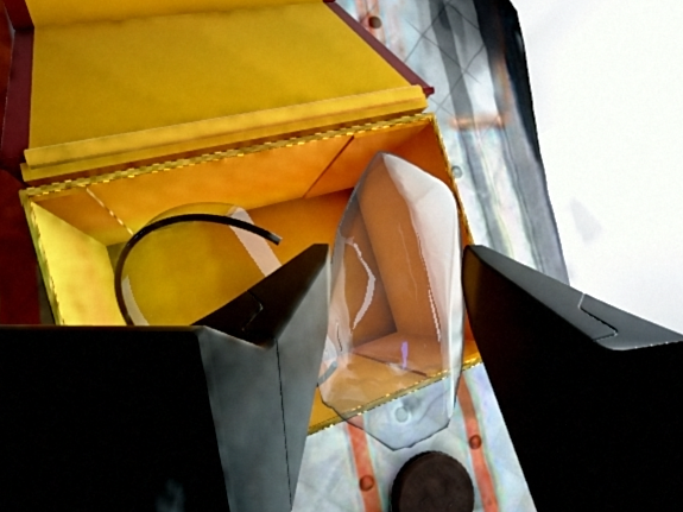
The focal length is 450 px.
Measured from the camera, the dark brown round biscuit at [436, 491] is 0.240 metres away.
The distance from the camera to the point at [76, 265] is 0.153 metres.
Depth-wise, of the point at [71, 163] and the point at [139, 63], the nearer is the point at [71, 163].
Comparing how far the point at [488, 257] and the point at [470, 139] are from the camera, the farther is the point at [470, 139].
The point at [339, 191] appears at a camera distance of 0.250 metres.
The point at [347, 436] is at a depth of 0.242 metres.
